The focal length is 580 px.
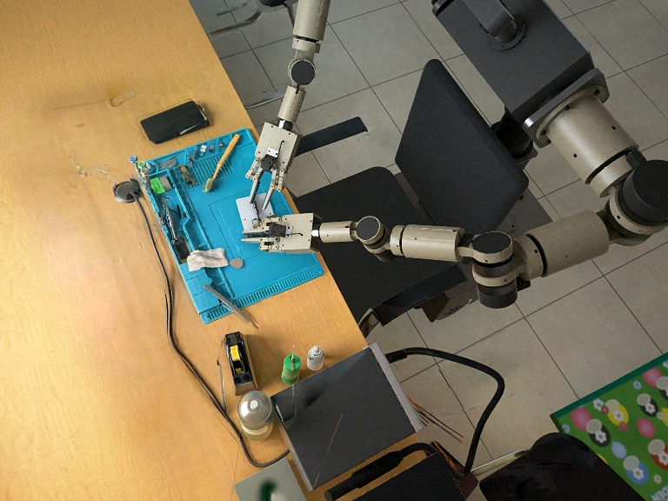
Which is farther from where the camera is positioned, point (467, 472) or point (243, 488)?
point (467, 472)

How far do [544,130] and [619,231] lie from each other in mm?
252

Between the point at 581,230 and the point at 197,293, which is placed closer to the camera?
the point at 581,230

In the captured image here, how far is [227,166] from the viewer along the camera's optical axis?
1.49m

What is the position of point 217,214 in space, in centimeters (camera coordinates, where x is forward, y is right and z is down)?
(142.4, -28.5, -8.8)

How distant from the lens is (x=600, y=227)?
1.14 metres

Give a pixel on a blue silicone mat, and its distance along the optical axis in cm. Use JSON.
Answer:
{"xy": [243, 288], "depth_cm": 134.6}

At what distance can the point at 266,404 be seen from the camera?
1.03m

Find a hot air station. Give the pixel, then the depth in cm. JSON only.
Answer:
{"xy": [344, 401], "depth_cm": 112.2}

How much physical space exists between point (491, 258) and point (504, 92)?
344 mm

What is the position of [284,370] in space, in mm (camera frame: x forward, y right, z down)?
(1174, -99, 242)

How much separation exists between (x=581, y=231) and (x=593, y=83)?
0.29m

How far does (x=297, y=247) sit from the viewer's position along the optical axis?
1279 millimetres

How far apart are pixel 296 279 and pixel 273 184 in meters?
0.23

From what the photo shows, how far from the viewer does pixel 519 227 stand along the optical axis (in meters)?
2.06

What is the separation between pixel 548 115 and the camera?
3.816 ft

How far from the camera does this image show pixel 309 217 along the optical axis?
128.3cm

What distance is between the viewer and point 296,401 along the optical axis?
1113 mm

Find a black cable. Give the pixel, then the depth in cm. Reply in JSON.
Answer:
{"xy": [174, 345], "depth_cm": 126.6}

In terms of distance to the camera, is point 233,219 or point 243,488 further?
point 233,219
